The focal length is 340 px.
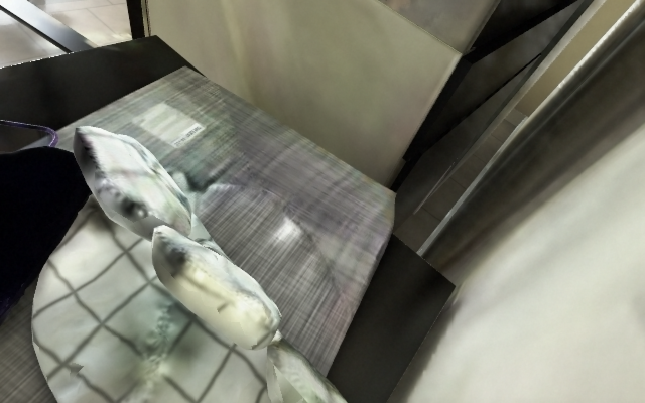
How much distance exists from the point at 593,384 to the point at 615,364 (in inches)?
0.42

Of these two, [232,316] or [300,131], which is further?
[300,131]

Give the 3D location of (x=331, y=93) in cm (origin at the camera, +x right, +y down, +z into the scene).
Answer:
(1.2, -15.3, 48.2)

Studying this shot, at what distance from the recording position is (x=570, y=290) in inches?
7.26

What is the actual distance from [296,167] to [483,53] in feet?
0.79

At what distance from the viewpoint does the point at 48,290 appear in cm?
23.6

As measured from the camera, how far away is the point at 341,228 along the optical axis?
0.35 m

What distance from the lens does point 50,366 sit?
0.21 metres

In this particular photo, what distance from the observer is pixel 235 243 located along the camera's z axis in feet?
1.01

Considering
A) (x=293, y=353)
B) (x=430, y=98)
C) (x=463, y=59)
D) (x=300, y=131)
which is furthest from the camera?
(x=300, y=131)

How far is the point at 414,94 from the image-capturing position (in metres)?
0.40

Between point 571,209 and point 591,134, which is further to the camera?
point 591,134

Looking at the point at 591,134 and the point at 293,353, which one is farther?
the point at 591,134

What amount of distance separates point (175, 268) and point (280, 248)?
0.419 feet

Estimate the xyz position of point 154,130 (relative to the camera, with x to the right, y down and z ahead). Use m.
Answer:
(-0.178, -0.075, 0.362)

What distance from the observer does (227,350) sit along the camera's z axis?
0.24 m

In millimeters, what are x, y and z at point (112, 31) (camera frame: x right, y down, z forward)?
(-1014, -819, 1648)

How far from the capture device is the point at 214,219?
1.039 ft

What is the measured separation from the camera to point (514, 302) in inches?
9.28

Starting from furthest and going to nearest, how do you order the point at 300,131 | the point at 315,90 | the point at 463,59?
the point at 300,131 → the point at 315,90 → the point at 463,59

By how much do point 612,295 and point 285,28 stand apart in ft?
1.54

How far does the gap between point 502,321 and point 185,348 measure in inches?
8.51

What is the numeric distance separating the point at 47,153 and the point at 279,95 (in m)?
0.35
